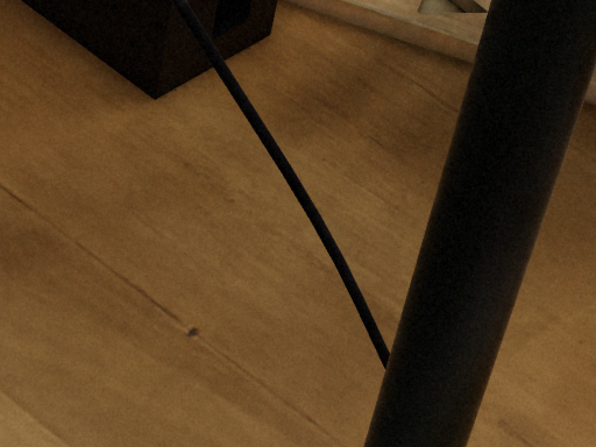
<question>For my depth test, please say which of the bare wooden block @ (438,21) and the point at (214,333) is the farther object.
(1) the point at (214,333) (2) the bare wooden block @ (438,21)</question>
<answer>(2) the bare wooden block @ (438,21)</answer>
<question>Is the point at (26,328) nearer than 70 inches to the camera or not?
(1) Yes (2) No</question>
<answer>(1) Yes</answer>
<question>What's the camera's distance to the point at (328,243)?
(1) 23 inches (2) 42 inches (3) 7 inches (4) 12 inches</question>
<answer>(1) 23 inches</answer>
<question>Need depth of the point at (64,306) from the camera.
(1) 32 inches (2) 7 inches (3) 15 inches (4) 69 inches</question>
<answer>(1) 32 inches</answer>
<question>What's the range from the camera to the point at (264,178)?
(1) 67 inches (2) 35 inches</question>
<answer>(2) 35 inches</answer>
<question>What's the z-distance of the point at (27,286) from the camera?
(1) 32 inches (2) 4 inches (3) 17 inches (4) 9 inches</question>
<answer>(1) 32 inches</answer>
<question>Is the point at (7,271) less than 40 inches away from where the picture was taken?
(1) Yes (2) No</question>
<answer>(1) Yes</answer>
